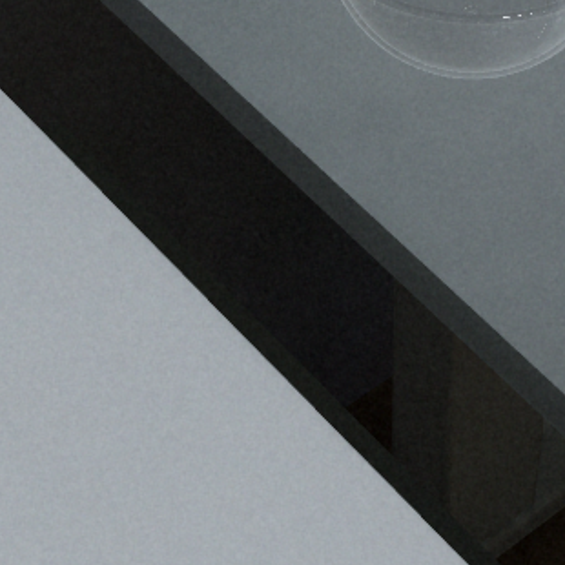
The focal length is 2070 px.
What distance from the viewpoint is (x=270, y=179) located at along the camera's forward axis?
1.142 m

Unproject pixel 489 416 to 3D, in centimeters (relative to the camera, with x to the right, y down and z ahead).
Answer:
(11.7, 7.6, 116.9)

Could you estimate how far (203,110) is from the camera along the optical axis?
1.061 m

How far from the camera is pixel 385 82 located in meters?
0.530

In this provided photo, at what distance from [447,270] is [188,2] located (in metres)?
0.112

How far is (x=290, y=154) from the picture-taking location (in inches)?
20.60

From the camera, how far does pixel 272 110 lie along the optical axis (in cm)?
52.6

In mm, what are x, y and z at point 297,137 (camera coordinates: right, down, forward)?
(4, -36, 520)

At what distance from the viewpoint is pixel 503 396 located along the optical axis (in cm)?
116.5

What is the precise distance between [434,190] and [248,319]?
0.056 m

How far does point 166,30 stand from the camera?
546 millimetres

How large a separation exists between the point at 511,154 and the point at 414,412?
2.184 feet

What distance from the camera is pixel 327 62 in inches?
21.07

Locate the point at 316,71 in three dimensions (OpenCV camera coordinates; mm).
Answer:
(9, -54, 533)

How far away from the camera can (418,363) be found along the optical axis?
113.1 cm

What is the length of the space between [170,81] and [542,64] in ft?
1.680

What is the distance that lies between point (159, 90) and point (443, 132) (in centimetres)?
52.1
